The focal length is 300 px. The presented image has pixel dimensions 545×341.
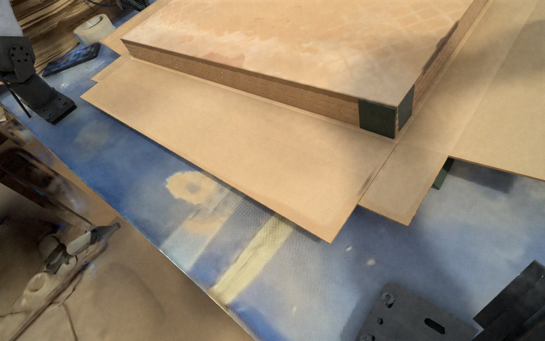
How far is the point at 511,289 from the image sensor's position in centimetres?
13.5

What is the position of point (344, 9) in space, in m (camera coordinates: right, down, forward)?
(0.109, -0.245, 0.449)

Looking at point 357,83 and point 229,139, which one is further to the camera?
point 229,139

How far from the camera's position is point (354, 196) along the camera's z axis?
1.000ft

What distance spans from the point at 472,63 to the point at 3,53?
2.721 feet

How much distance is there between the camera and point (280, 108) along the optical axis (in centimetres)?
42.3

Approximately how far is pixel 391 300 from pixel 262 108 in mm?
296

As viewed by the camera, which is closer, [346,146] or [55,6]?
[346,146]

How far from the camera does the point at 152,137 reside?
46.7 centimetres

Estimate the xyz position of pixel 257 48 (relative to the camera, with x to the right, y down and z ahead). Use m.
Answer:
(-0.022, -0.186, 0.451)

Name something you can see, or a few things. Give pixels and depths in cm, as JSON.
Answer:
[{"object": "dark green corner protector", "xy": [382, 116], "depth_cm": 31.9}, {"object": "brown rectangular slab", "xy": [301, 91], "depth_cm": 37.9}, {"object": "black phone", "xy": [91, 51], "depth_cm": 84.2}]

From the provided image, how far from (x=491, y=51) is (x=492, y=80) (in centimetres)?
5.7

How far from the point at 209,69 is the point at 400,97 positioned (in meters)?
0.313

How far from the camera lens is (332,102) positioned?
357mm

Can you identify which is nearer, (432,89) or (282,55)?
(432,89)

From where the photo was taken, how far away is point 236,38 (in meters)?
0.490

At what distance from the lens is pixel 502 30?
390mm

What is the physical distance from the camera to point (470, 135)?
0.306m
